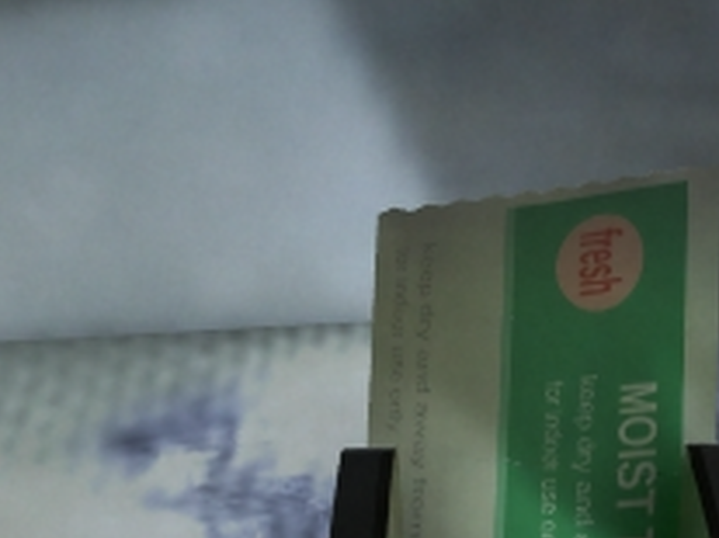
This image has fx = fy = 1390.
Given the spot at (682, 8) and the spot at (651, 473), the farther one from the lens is the spot at (682, 8).
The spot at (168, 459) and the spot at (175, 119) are 0.083 metres apart.
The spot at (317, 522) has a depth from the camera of 0.313 metres.
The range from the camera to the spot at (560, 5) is 0.341 metres.
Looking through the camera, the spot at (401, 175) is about 0.355 metres away.
